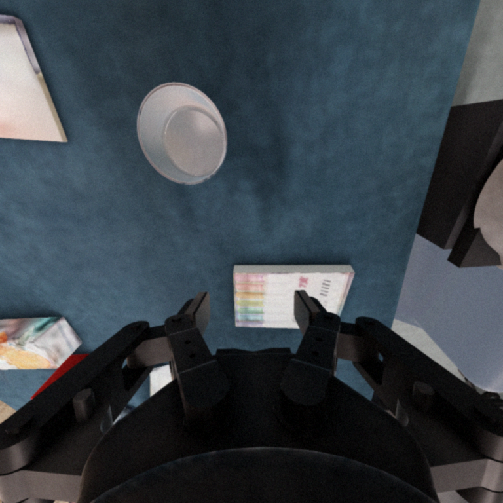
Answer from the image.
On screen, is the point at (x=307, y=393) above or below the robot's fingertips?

Below

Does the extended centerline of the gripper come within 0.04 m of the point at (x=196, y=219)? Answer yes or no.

No

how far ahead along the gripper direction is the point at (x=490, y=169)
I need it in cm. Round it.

6 cm

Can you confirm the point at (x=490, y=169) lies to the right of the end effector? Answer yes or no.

Yes

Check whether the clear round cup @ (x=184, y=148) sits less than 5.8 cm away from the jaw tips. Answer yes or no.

No

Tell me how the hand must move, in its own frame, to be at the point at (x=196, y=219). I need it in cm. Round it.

Left by 6 cm; up by 6 cm; forward by 7 cm

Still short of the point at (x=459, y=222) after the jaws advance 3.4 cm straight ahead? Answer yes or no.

Yes

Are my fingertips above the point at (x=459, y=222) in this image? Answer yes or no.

No

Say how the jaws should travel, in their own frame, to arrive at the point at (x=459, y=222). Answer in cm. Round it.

Right by 22 cm; up by 6 cm; forward by 7 cm

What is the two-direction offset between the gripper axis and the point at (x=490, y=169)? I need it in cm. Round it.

Right by 22 cm; up by 11 cm

